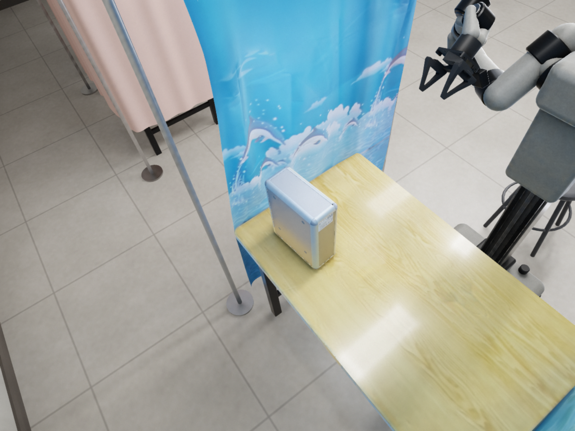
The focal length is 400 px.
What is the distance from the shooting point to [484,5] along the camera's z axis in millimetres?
916

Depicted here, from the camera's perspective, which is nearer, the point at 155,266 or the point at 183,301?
the point at 183,301

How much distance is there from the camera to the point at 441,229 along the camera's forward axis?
1.347 meters

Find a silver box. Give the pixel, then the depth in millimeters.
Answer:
(316, 216), 1068 millimeters

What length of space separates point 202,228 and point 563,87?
6.057 feet

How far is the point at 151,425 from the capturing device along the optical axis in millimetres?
1742

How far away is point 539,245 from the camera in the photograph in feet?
6.564

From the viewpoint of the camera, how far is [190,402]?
1786 millimetres

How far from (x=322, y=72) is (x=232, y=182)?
0.414 meters

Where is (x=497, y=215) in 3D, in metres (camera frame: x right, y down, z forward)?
(1.103, -0.001, 2.092)

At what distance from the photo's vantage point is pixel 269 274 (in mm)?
1298

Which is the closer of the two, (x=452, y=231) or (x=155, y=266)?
(x=452, y=231)

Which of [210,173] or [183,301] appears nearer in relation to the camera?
[183,301]

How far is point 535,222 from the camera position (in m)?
1.486

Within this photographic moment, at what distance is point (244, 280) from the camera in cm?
211.5

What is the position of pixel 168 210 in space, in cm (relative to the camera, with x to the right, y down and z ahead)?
(-72.8, -2.9, 242.5)

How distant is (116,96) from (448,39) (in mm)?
1791

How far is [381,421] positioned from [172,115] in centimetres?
202.3
